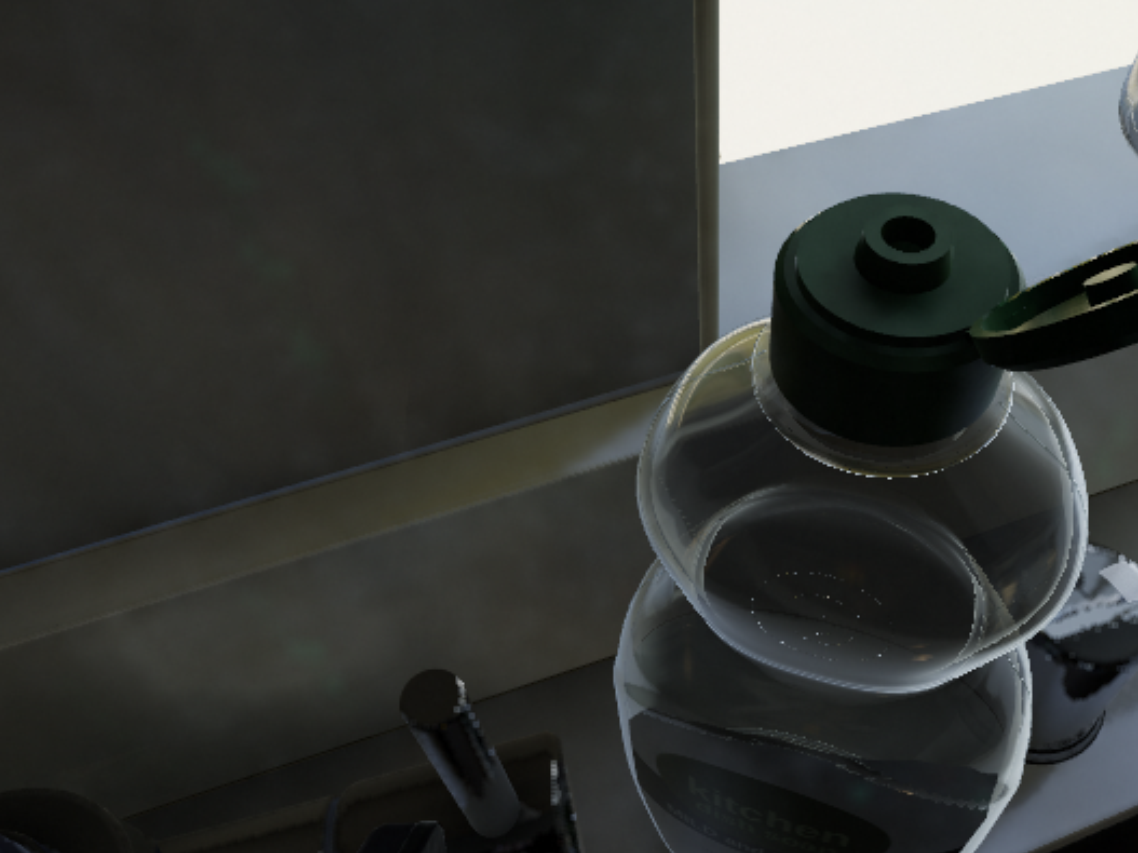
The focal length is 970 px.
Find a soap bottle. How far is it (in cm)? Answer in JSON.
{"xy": [782, 666], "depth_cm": 14.8}
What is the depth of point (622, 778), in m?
0.295
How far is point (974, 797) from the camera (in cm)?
17.8
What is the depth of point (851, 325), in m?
0.103
